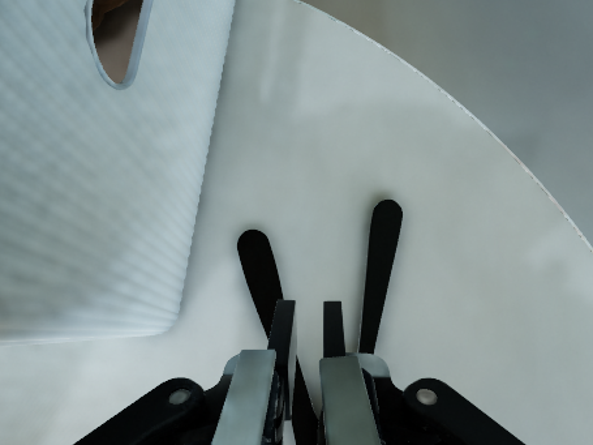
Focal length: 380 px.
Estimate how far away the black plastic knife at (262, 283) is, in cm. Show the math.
True size ≈ 1.9 cm
Edge pixels: (247, 288), (280, 278)
Apparent size = √((280 − 247)² + (288 − 278)²) = 34 px
Depth = focal length × true size / apparent size = 380 × 1.9 / 34 = 21.2 cm
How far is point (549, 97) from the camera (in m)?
0.458
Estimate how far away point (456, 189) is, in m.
0.233
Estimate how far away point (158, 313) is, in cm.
19.0
